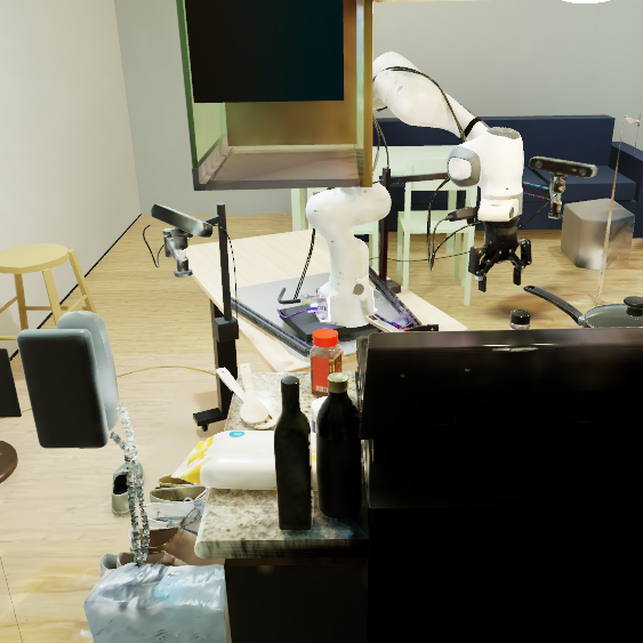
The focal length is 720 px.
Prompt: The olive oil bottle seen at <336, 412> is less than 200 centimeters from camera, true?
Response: Yes.

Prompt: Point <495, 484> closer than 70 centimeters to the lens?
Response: No.

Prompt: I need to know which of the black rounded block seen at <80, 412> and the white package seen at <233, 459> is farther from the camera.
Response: The white package.

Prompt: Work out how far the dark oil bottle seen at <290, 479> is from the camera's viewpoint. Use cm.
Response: 116.1 centimeters.

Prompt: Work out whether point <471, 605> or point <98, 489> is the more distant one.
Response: Point <98, 489>.

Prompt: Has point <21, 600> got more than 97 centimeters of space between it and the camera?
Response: Yes.

